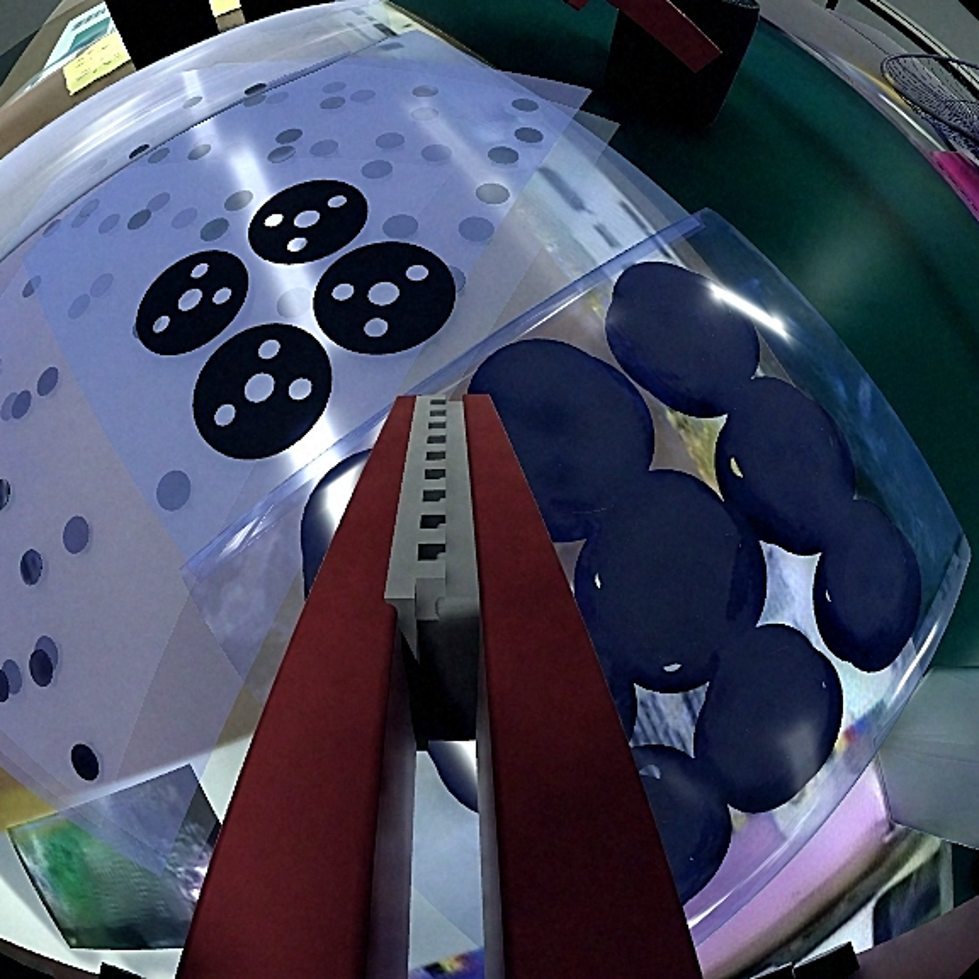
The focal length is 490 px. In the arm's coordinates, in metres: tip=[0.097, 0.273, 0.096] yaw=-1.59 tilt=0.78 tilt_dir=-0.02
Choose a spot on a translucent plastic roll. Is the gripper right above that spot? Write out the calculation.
Translucent plastic roll: pixel (148, 102)
Where the gripper would land: (447, 520)
Offset right in the picture ≈ -0.140 m
Offset up in the picture ≈ 0.195 m
Picture right, in the arm's axes = (cos(yaw), sin(yaw)) = (cos(-1.59), sin(-1.59)) = (-0.019, -1.000)
Picture up, in the arm's axes = (-sin(yaw), cos(yaw)) = (1.000, -0.019)
Move = offset right × picture right + offset up × picture up = -0.140 × (-0.019, -1.000) + 0.195 × (1.000, -0.019) = (0.198, 0.136) m
Goal = tip + move = (0.097, 0.273) + (0.198, 0.136) = (0.295, 0.409) m
Distance to move = √(0.198² + 0.136²) = 0.240 m
Lined up (within 0.02 m)? 0.240 ≥ 0.02, so no
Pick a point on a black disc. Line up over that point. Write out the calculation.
Black disc: pixel (369, 281)
Where the gripper would land: (447, 520)
Offset right in the picture ≈ -0.025 m
Offset up in the picture ≈ 0.082 m
Picture right, in the arm's axes = (cos(yaw), sin(yaw)) = (cos(-1.59), sin(-1.59)) = (-0.019, -1.000)
Picture up, in the arm's axes = (-sin(yaw), cos(yaw)) = (1.000, -0.019)
Move = offset right × picture right + offset up × picture up = -0.025 × (-0.019, -1.000) + 0.082 × (1.000, -0.019) = (0.082, 0.023) m
Goal = tip + move = (0.097, 0.273) + (0.082, 0.023) = (0.179, 0.296) m
Distance to move = √(0.082² + 0.023²) = 0.085 m
Lined up to begin with (within 0.02 m)? 0.085 ≥ 0.02, so no
